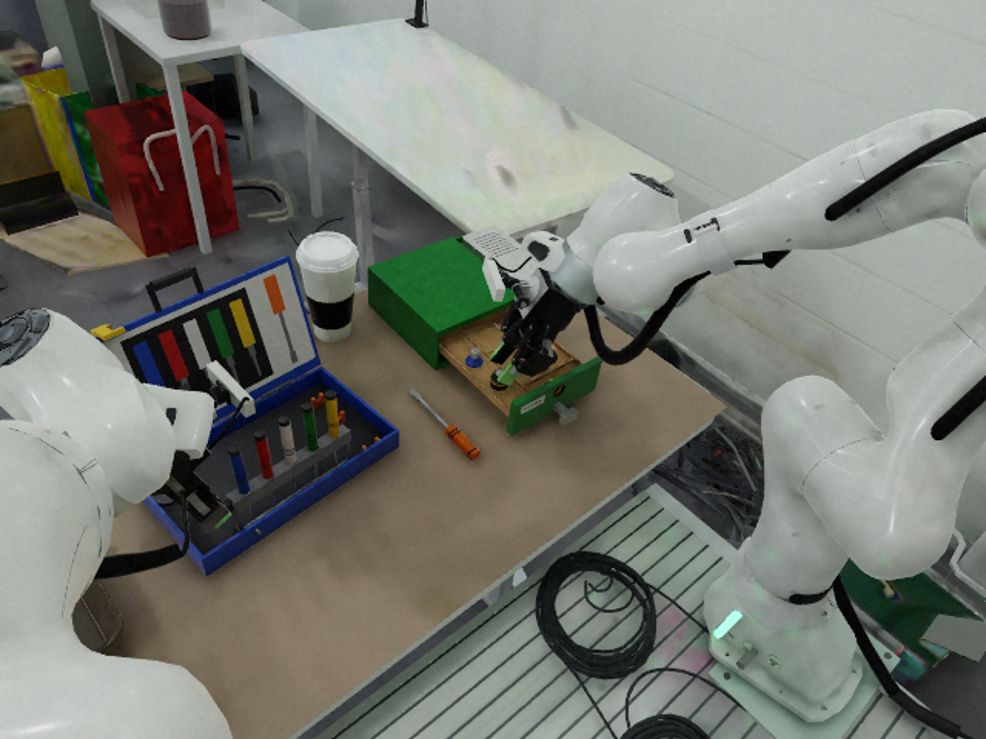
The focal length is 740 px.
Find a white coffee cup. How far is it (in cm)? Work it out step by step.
Location: (322, 300)
Opposite edges: (308, 302), (352, 302)
Span in pixels = 352 - 308 = 44 px
Actual span ~ 7.0 cm
Distance from the camera = focal length * actual span / span in pixels = 740 * 7.0 / 44 = 117.7 cm
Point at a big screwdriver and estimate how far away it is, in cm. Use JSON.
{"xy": [470, 451], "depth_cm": 107.2}
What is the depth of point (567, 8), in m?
2.443
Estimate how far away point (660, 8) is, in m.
2.190
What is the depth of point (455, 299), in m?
1.219
